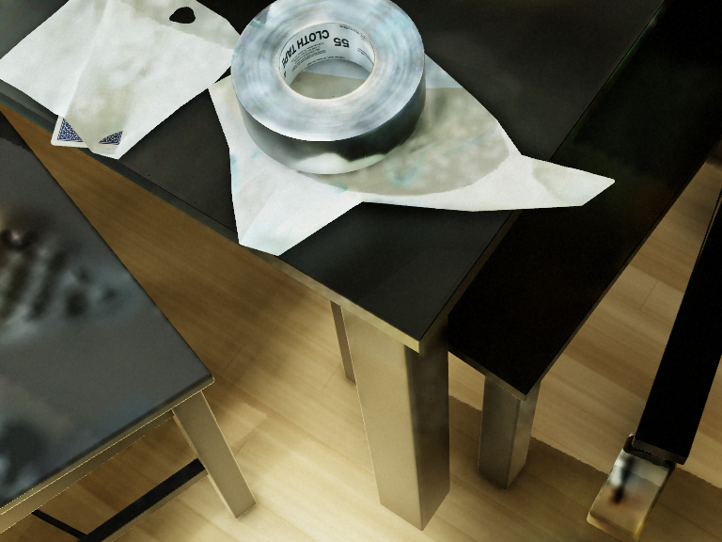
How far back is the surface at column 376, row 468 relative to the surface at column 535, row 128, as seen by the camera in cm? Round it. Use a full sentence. The surface at column 376, row 468 is farther from the camera than the surface at column 535, row 128 by 48 cm.
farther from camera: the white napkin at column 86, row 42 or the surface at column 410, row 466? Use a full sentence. For the white napkin at column 86, row 42 versus the surface at column 410, row 466, the deeper object is the surface at column 410, row 466.
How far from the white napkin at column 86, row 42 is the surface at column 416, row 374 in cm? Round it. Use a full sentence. Between the surface at column 416, row 374 and the white napkin at column 86, row 42, the distance is 42 cm.
